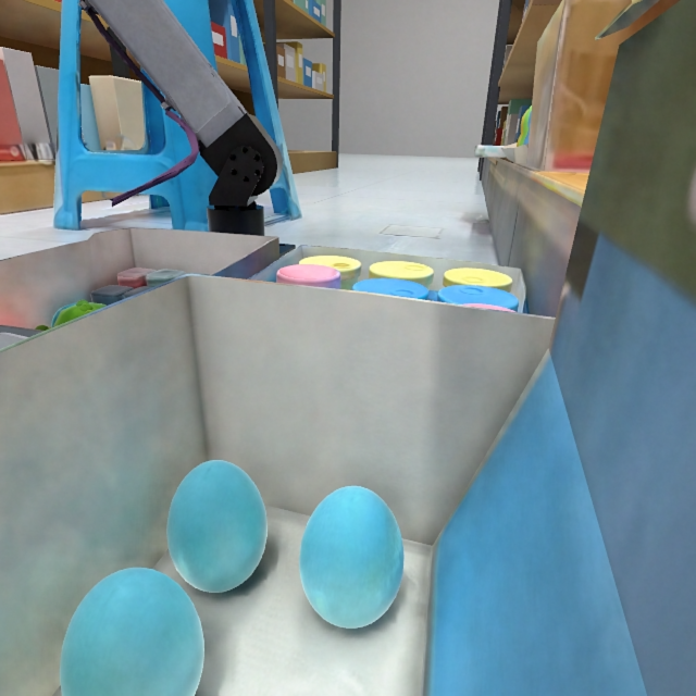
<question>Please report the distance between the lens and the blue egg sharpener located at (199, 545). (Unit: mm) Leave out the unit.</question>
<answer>131</answer>
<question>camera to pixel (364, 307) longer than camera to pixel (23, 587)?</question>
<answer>yep</answer>
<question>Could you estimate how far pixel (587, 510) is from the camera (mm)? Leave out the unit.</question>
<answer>72</answer>
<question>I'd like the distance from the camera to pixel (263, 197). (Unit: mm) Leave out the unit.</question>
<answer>1255</answer>
